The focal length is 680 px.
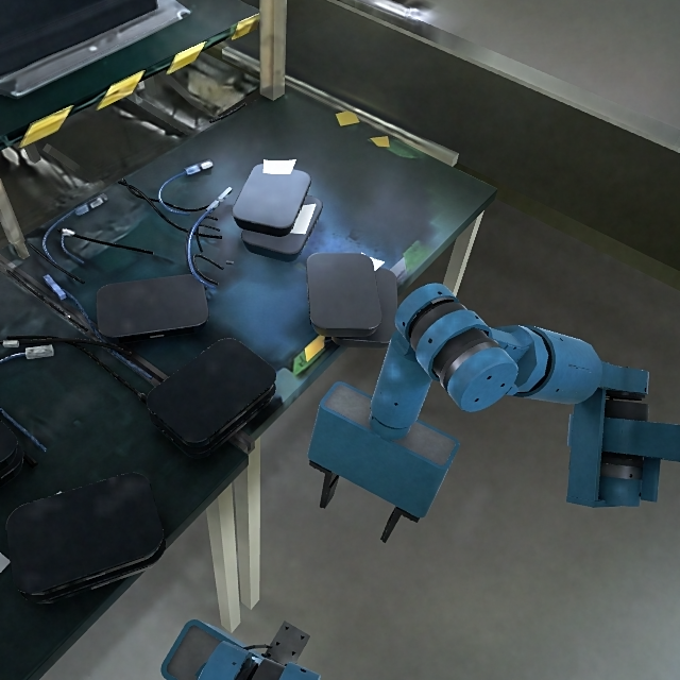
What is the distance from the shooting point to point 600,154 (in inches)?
60.06

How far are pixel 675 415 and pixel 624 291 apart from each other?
19.99 inches

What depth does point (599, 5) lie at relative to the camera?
1963 millimetres

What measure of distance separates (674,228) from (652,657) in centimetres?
97.3

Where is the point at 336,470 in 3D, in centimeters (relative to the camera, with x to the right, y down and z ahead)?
(-0.4, 13.8, 71.9)

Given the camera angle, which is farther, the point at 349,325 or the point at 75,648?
the point at 75,648

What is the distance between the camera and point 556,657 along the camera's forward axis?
1.536m

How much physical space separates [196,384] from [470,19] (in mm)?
1408

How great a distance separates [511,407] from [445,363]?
1.511m

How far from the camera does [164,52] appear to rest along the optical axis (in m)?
1.256

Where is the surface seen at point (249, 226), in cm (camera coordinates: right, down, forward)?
(-15.5, -19.3, 115.3)

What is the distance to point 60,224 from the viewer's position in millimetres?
1176

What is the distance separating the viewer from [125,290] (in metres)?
1.054

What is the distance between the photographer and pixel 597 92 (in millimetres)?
1641

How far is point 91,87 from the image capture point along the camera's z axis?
1161 mm

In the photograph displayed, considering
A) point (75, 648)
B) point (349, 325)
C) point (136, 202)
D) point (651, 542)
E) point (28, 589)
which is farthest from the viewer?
point (651, 542)

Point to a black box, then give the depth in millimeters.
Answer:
(180, 294), 1058 millimeters

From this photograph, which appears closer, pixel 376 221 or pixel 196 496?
pixel 196 496
